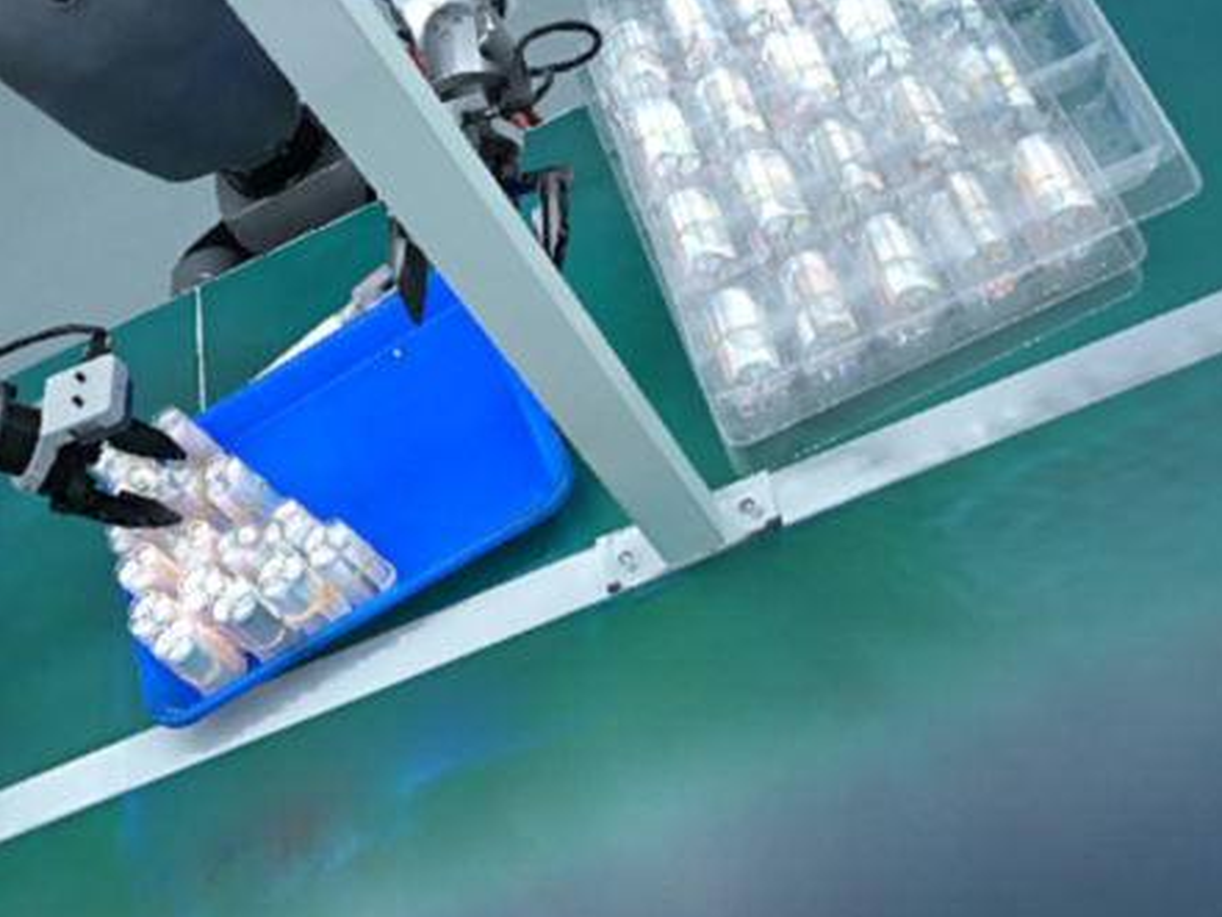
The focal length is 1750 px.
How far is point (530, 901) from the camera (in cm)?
102.0
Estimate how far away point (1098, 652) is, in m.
0.950
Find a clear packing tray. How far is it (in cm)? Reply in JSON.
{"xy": [968, 195], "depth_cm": 103.2}
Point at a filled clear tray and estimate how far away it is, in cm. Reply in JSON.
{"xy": [757, 414], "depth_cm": 106.7}
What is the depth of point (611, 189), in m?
1.303
